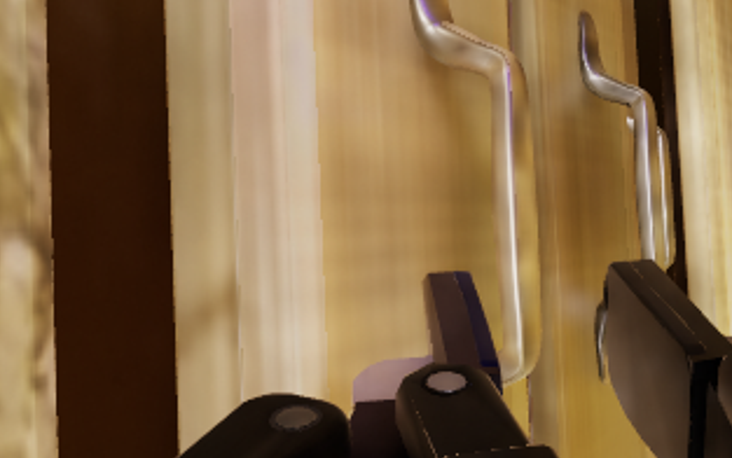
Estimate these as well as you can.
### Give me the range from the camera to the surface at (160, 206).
Along the camera's viewing axis, the surface at (160, 206) is 326 mm out.

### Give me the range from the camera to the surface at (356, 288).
Along the camera's viewing axis, the surface at (356, 288) is 198 mm out.

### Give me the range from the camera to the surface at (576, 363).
Along the camera's viewing axis, the surface at (576, 363) is 332 mm out.

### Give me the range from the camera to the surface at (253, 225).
Along the camera's viewing axis, the surface at (253, 225) is 174 mm out.

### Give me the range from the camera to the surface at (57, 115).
Along the camera's viewing axis, the surface at (57, 115) is 347 mm out.

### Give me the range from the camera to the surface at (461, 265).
Along the camera's viewing axis, the surface at (461, 265) is 243 mm out.

